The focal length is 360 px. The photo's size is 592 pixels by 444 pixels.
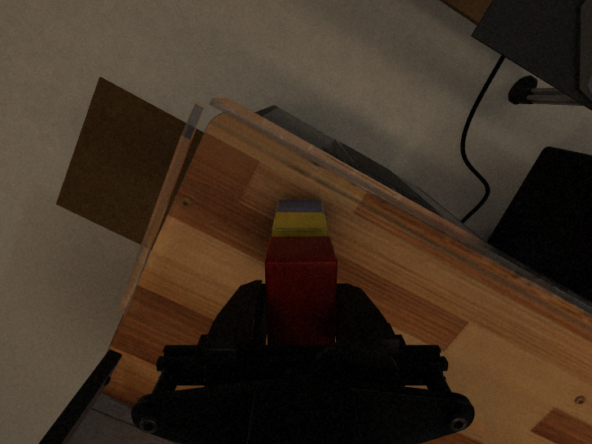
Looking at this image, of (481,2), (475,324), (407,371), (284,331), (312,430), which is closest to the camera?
(312,430)

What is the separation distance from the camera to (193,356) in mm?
126

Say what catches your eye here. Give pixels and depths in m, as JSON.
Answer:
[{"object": "red wooden arch block", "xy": [296, 276], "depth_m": 0.148}]

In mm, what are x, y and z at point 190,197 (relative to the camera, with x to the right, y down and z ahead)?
(-68, -16, 235)

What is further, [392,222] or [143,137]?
[143,137]

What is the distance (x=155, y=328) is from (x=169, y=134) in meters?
0.565

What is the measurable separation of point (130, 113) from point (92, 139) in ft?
0.335

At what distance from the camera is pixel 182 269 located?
0.252 m

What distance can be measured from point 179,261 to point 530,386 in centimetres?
28.3

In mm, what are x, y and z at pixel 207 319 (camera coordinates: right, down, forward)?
(-65, 72, 266)

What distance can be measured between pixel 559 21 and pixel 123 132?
763mm

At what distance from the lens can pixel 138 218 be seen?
807 millimetres

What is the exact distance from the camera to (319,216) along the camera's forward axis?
0.196 metres

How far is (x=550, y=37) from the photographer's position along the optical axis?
0.495ft

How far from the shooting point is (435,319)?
263mm

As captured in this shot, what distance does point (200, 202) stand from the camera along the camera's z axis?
23.6cm

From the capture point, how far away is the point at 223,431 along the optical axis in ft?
0.361

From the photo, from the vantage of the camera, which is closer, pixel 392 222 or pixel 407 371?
pixel 407 371
